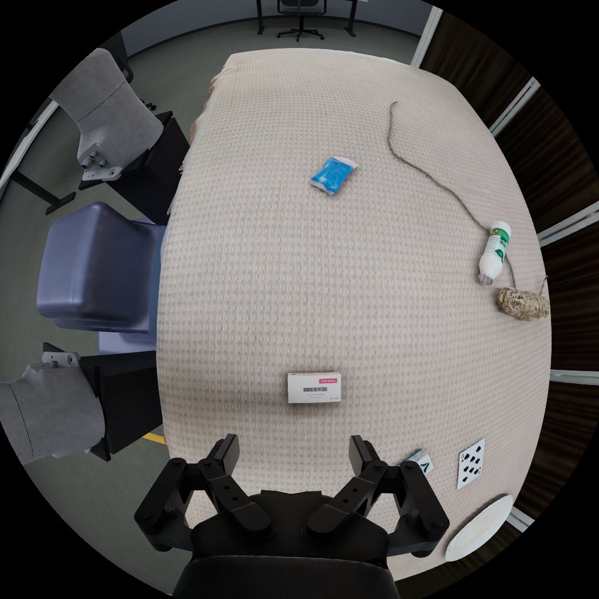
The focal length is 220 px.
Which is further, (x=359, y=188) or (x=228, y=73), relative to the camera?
(x=228, y=73)

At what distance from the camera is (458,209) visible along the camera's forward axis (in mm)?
268

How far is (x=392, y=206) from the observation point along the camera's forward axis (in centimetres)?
26.4

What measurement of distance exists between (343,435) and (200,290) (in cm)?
24.1

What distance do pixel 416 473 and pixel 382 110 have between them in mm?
517

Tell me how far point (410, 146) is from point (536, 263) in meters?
0.349

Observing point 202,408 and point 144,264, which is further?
point 144,264

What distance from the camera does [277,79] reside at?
31.2 centimetres

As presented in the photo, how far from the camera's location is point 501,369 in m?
0.235

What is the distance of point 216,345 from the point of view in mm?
238

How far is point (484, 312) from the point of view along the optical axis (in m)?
0.246

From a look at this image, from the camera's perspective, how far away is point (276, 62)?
33.0 cm

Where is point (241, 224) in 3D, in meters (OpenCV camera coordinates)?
(-0.071, -0.093, 0.259)

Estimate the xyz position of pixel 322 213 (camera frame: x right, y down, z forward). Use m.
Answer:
(0.028, -0.106, 0.261)

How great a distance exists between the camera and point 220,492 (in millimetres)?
72

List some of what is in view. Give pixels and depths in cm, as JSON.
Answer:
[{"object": "playing card", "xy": [466, 470], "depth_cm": 20.7}, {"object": "camouflage rope", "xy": [529, 303], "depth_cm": 21.1}, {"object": "blue packet", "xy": [333, 181], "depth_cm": 25.5}]

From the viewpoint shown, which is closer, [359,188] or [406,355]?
[406,355]

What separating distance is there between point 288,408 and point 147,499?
0.185 m
